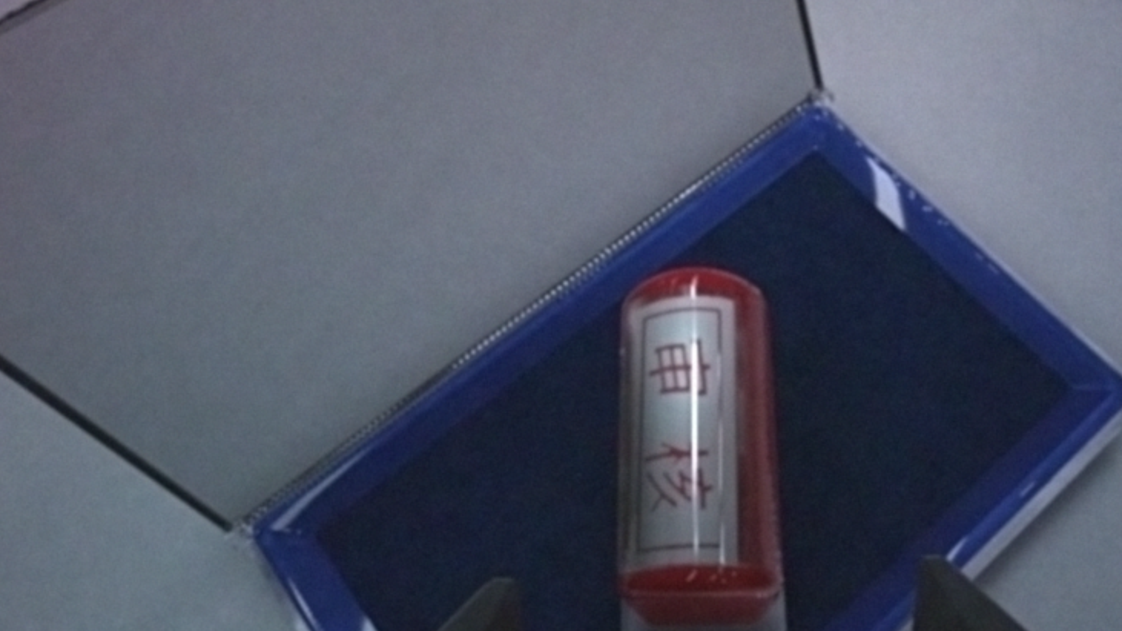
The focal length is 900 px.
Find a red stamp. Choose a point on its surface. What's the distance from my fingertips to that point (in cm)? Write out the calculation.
Where the fingertips would meet: pixel (716, 606), depth ≈ 11.0 cm
Red stamp: pixel (677, 539), depth ≈ 9.9 cm
Ahead = object depth - fingertip depth = 9.9 - 11.0 = -1.1 cm
Right of the fingertips ≈ -0.5 cm
Down from the fingertips ≈ -1.2 cm
Total distance = √(ahead² + right² + down²) = √((-1.1)² + (-0.5)² + (-1.2)²) = 1.7 cm
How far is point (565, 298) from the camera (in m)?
0.170
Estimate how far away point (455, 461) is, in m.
0.158
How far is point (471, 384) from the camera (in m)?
0.163
